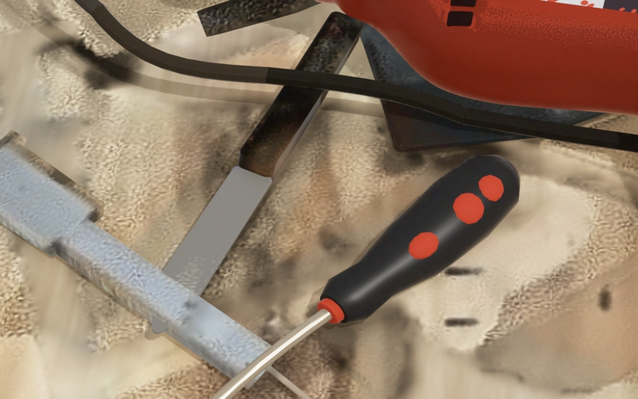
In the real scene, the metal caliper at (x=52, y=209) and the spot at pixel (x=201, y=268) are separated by 7.0 cm, point to point.
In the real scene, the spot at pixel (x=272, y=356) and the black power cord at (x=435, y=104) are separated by 13.5 cm, point to point.
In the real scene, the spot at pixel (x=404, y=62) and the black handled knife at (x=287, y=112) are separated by 6.1 cm, point to point.
